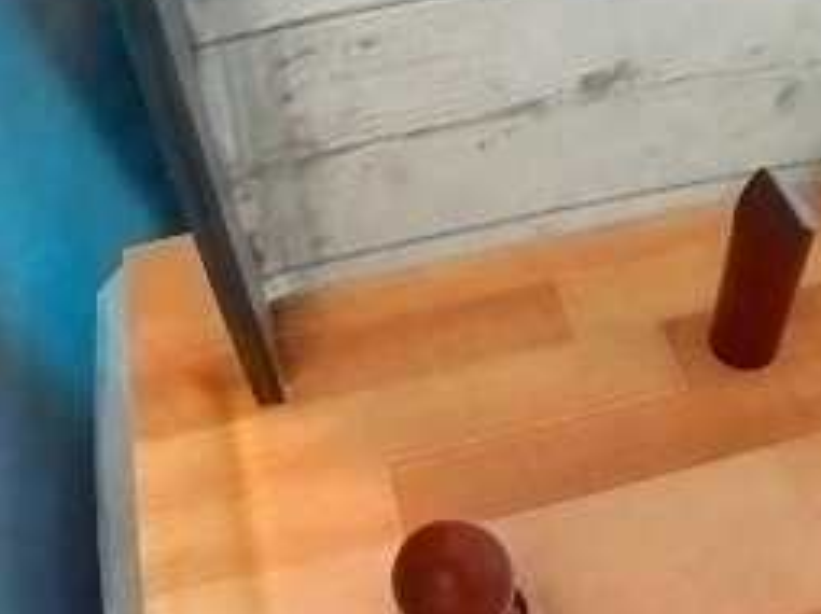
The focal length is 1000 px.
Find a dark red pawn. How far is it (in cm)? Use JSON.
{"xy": [473, 576], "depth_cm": 22.8}
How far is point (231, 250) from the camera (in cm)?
28.0
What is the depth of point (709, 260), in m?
0.379
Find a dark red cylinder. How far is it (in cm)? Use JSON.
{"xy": [741, 328], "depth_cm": 33.0}
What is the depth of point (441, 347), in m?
0.353
